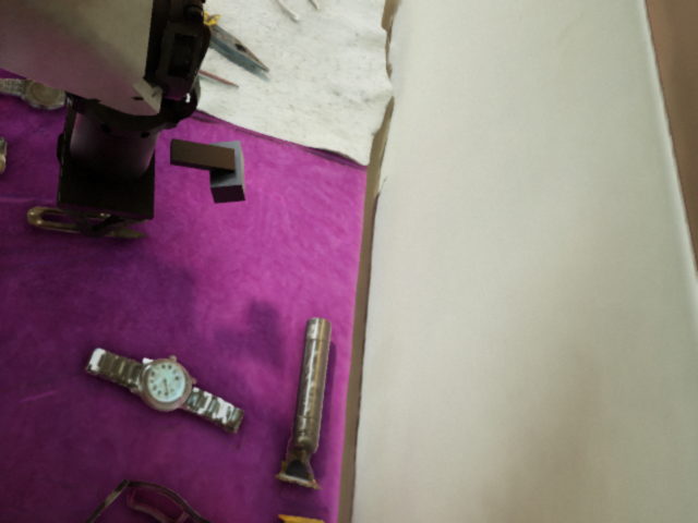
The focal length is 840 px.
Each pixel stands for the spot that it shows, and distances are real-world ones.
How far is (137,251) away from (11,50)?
30.0 cm

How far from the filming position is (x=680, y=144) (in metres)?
0.403

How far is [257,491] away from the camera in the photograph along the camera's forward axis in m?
0.648

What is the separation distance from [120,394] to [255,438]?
0.364 feet

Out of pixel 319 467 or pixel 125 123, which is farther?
pixel 319 467

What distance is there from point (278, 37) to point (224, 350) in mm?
378

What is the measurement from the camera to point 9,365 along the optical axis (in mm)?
622

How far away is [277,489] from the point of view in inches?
25.79

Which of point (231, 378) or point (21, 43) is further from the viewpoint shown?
point (231, 378)

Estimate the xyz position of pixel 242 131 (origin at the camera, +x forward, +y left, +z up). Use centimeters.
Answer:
(82.0, 10.4, 12.7)

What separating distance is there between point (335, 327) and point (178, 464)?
190mm

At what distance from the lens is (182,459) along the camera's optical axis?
63.7cm

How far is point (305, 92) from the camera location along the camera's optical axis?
0.879m

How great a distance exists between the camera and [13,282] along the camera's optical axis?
2.149 ft

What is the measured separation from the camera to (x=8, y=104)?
28.83 inches

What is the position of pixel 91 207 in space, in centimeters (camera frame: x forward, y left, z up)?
(58.7, 18.0, 3.8)

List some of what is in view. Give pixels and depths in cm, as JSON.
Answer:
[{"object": "yellow needle nose pliers", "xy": [236, 51], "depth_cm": 85.0}, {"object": "thread snips", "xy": [35, 219], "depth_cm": 67.3}, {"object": "grey trimmer", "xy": [311, 400], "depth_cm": 67.7}, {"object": "white faced silver watch", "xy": [176, 391], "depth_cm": 64.7}, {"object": "eyeglasses", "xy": [158, 502], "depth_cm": 59.4}]

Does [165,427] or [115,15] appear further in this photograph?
[165,427]
